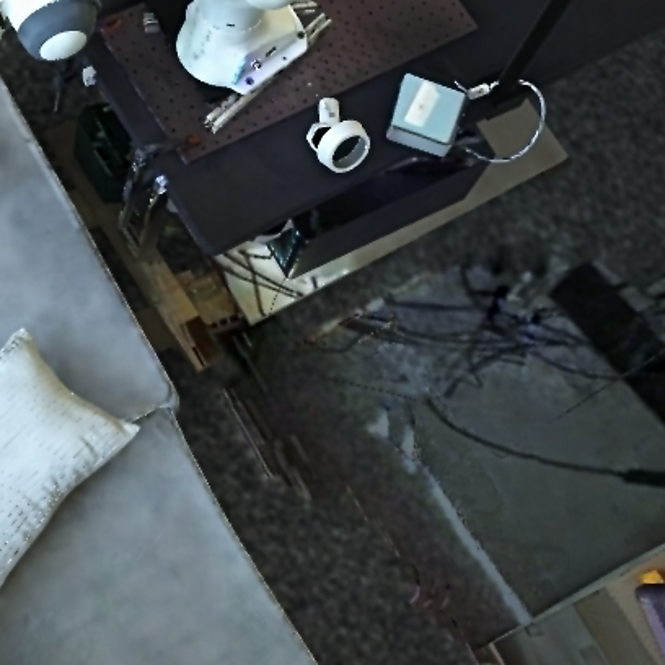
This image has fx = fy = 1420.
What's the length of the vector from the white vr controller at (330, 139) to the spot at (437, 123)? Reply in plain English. They're about 0.2 m apart.
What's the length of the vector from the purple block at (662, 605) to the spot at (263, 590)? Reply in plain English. They're about 0.7 m apart.
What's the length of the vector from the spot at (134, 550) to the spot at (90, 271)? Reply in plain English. They're about 0.5 m apart.
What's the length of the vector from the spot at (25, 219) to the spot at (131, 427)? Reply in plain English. They're about 0.5 m apart.
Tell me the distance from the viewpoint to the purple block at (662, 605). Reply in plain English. 2.3 m from the camera.
